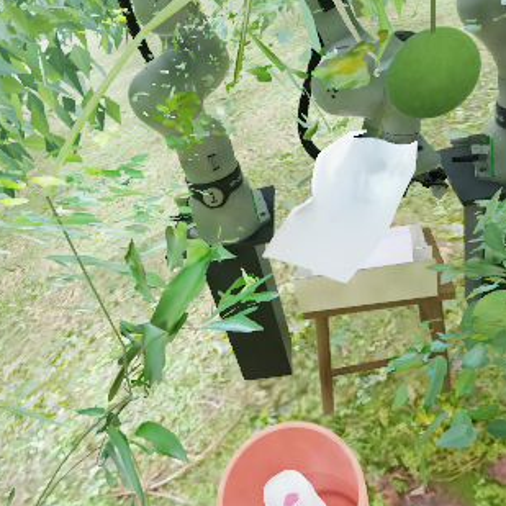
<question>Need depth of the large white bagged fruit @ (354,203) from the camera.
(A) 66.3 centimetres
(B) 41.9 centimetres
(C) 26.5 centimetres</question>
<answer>B</answer>
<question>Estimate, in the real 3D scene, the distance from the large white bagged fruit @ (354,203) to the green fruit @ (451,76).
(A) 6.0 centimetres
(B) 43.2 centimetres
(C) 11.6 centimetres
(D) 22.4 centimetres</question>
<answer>C</answer>
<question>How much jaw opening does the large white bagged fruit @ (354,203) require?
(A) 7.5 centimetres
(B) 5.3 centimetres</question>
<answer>A</answer>
